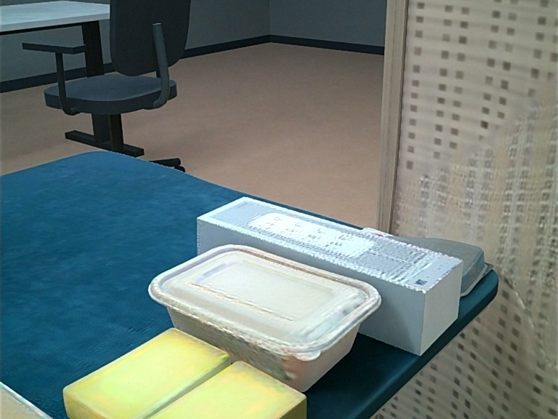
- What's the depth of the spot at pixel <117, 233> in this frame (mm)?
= 814
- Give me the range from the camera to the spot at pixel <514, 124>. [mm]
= 686
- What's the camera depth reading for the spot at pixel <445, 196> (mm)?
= 792
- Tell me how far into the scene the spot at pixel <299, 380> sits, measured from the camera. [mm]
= 519
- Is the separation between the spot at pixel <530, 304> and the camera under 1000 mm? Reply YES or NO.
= YES
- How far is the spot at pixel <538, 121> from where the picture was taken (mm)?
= 653
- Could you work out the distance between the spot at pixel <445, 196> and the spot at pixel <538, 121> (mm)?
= 165
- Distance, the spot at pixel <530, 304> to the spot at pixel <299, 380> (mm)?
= 309
